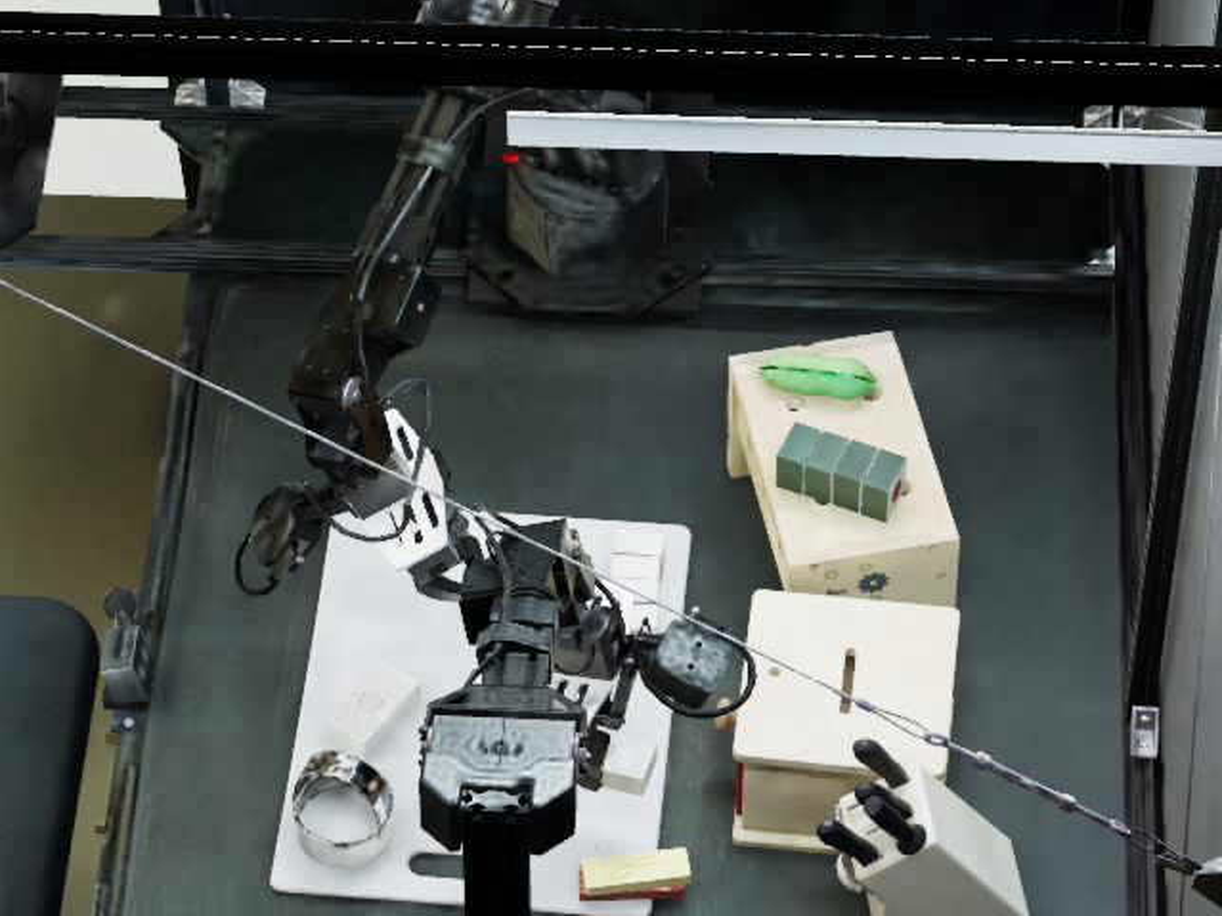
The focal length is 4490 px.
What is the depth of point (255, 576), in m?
3.427
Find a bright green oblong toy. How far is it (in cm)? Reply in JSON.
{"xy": [823, 387], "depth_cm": 334.0}
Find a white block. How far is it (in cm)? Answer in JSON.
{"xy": [385, 710], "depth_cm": 330.6}
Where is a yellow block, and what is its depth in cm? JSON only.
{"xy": [633, 865], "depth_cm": 321.1}
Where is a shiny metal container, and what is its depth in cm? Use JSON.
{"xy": [352, 773], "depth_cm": 320.7}
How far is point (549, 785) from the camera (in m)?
2.730
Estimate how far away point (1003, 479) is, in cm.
346.7
